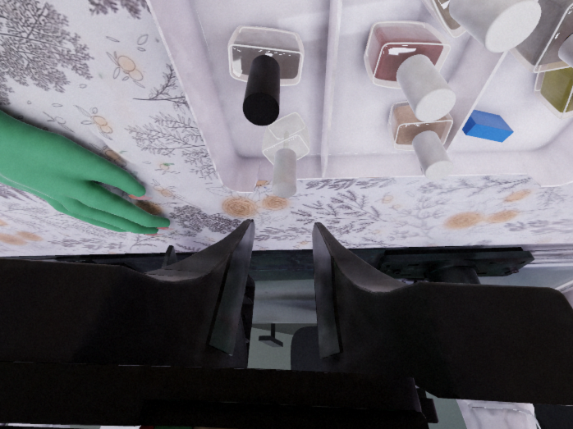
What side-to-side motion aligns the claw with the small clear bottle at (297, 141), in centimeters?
0.8 to the right
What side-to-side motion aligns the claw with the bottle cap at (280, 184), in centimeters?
0.2 to the left
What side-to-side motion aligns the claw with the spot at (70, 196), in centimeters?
18.7 to the left
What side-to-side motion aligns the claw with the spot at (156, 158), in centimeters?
11.9 to the left
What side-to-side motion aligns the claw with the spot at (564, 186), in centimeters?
27.0 to the right
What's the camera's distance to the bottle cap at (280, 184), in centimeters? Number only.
14.8
